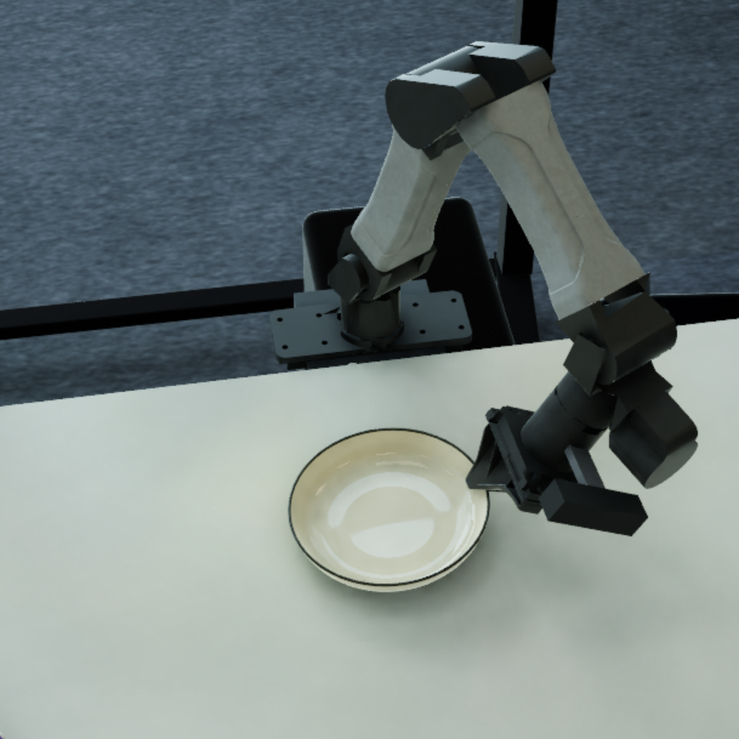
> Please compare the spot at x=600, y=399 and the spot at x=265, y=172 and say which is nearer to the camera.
the spot at x=600, y=399
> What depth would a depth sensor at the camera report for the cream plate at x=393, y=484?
167 centimeters
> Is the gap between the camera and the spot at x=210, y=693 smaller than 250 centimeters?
yes
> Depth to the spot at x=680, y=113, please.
334 centimeters
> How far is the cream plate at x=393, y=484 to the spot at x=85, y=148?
175 centimeters
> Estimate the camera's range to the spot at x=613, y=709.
152 centimeters
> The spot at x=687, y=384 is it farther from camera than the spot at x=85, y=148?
no
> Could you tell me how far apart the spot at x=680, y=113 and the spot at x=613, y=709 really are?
201 centimeters
